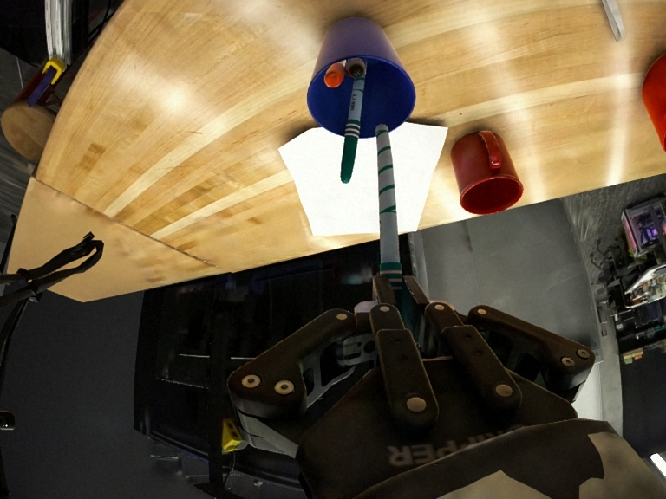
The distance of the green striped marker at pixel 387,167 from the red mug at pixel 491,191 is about 278 millimeters.
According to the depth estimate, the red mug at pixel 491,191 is 375 millimeters from the camera.
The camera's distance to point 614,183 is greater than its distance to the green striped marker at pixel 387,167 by 213 millimeters.
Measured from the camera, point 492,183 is 376 millimeters away.
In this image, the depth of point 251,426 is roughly 76 millimeters.
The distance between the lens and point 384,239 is 167 millimeters.
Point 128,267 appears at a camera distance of 815 millimeters.
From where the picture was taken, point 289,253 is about 700 millimeters away.
